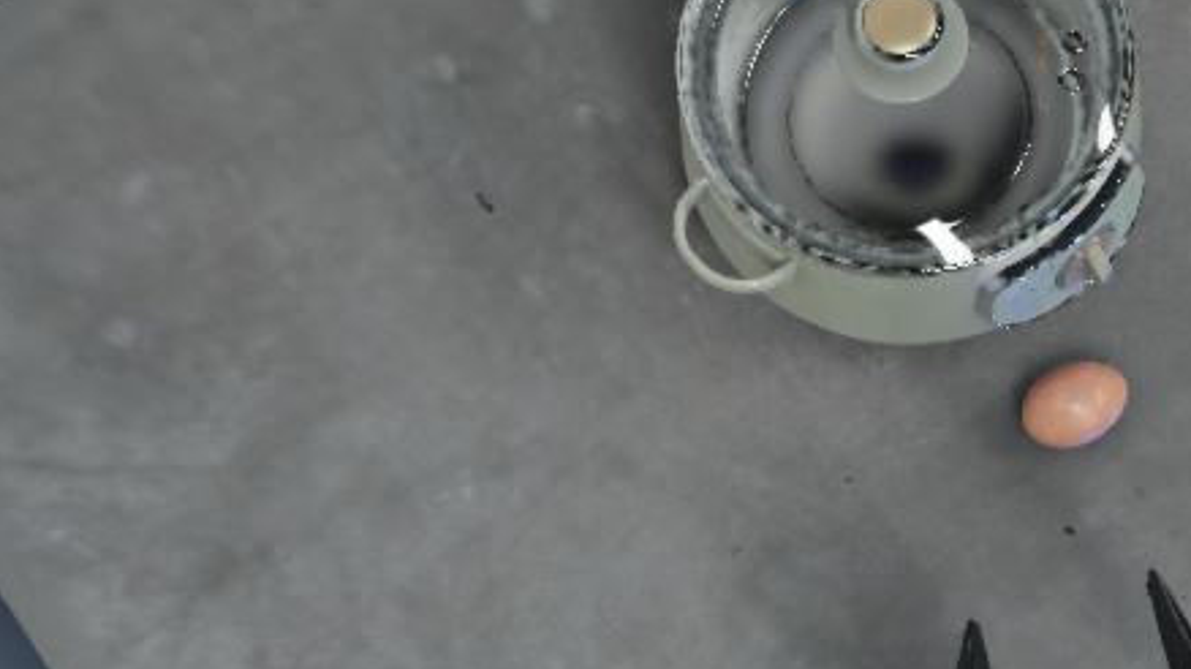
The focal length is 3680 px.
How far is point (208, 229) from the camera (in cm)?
205.5
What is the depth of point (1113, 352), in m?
1.989
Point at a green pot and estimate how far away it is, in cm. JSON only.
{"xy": [1004, 284], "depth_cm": 188.7}
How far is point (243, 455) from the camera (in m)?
2.011
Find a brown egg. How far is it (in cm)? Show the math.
Location: (1072, 412)
Endpoints: (1025, 428), (1125, 378)
Size in the image = √((1125 - 1025)² + (428 - 378)²) = 112 px
Physical size ≈ 5.9 cm
Distance = focal length · physical size / size in the image = 3680 · 5.9 / 112 = 193.9 cm
